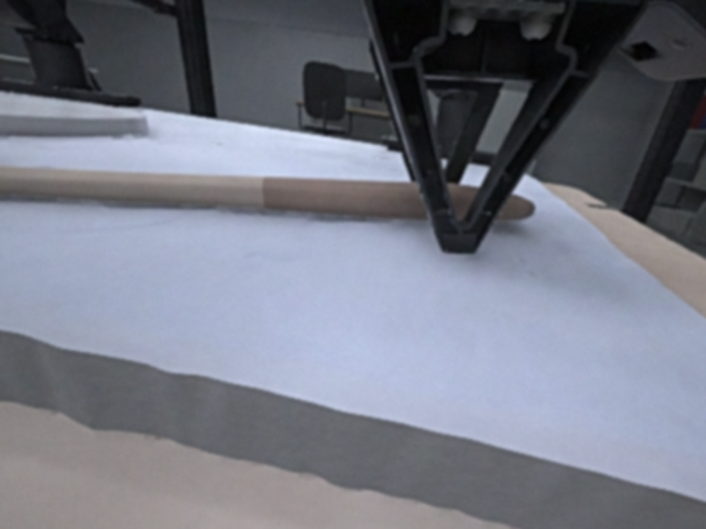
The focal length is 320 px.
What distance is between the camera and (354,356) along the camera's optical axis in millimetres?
64

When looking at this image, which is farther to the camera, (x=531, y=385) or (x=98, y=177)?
(x=98, y=177)

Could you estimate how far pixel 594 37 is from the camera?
0.079 metres

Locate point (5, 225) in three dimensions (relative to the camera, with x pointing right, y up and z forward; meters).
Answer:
(-0.095, 0.010, 0.116)

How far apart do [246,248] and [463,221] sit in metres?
0.074

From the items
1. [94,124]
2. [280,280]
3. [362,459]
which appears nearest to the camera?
[362,459]

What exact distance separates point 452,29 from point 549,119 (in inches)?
1.57

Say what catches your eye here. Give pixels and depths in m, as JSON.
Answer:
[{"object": "ladle", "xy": [370, 198], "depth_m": 0.138}]

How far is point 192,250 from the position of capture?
0.106 meters

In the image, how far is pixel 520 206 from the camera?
0.140 m

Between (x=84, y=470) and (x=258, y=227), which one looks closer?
(x=84, y=470)

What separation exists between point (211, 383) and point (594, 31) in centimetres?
12.7

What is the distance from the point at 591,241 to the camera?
139mm

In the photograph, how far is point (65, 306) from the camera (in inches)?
3.08

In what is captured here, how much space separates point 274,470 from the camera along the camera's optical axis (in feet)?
0.211

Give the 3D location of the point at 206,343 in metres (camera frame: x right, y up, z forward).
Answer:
(-0.025, -0.015, 0.067)

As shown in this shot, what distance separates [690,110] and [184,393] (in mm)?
1728

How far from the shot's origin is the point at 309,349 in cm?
6.6
